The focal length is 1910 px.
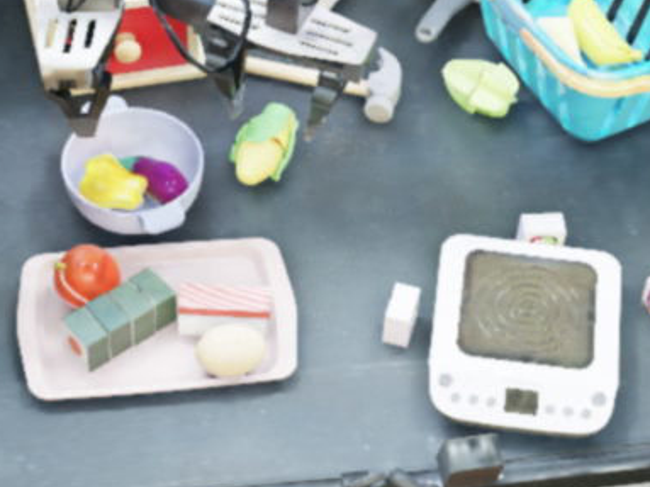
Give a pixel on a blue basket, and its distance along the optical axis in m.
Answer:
[582, 119], 1.717 m

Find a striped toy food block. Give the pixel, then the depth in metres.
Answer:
[223, 302], 1.579 metres

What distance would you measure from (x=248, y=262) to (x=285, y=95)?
20.2 cm

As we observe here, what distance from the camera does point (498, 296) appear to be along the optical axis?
1.599 metres

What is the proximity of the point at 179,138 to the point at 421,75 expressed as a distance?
0.257 m

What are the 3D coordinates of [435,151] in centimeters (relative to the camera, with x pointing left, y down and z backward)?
(-10.1, -8.4, -174.4)

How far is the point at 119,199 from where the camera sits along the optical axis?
163.4 centimetres

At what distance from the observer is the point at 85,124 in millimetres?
1552

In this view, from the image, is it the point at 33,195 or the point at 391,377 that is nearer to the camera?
the point at 391,377

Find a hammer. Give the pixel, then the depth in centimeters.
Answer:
(382, 90), 175.6 centimeters

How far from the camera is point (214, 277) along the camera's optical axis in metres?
1.638

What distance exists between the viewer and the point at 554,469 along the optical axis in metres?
1.535

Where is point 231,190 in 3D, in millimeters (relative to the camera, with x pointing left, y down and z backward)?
(82, -47, -1703)

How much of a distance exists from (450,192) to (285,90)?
190 millimetres

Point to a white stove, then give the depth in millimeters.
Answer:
(542,314), 1589 millimeters

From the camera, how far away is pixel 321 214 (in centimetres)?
169.1

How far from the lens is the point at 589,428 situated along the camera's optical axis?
1.532 metres

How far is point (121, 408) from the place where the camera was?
1.553m

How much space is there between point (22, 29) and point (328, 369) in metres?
0.477
